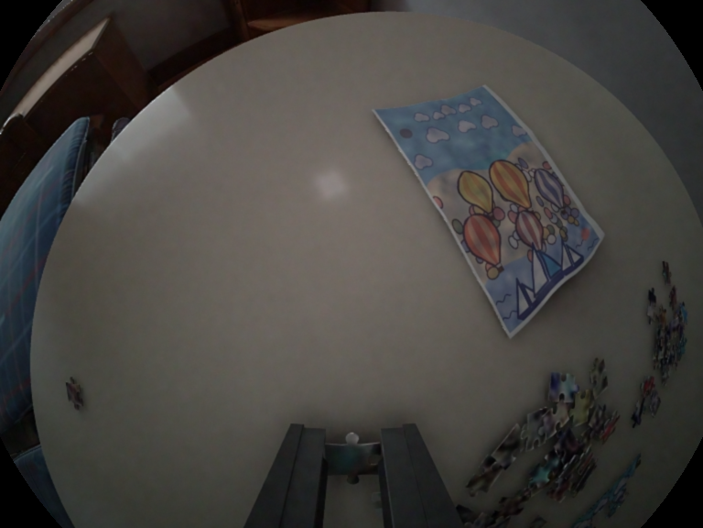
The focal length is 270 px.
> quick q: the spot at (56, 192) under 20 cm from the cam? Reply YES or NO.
NO
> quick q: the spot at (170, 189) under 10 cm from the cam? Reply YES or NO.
NO
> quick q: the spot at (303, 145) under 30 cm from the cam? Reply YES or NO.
YES
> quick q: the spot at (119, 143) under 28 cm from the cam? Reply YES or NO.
YES
